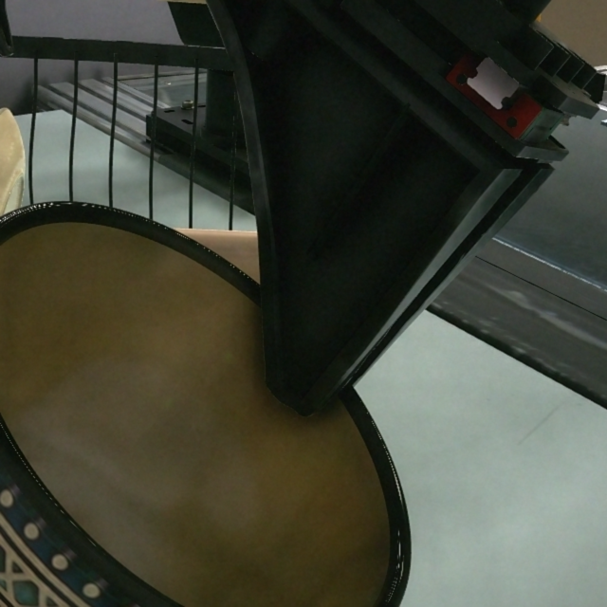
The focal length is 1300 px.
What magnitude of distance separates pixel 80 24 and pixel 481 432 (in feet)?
2.510

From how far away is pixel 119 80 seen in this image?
1.350m

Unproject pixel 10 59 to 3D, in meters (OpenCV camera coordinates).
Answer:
(-0.288, -0.240, 1.277)

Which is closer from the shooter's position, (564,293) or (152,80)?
(564,293)

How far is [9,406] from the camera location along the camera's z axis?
29.4 centimetres

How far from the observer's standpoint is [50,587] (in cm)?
22.0

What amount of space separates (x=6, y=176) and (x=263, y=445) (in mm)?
423

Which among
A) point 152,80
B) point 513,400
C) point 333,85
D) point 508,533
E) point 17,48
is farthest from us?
point 152,80

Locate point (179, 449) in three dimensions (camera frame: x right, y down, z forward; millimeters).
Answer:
(-30, 35, 316)

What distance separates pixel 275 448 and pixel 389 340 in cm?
3.8

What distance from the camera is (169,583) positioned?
0.298 m

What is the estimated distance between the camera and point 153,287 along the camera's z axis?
307 millimetres

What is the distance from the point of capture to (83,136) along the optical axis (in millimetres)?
1166

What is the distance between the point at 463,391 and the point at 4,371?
492 millimetres

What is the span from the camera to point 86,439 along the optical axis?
0.309 metres

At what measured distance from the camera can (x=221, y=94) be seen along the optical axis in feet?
3.437

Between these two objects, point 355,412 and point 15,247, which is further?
point 355,412

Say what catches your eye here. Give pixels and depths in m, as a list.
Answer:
- black dish rack (78,50): 0.830 m
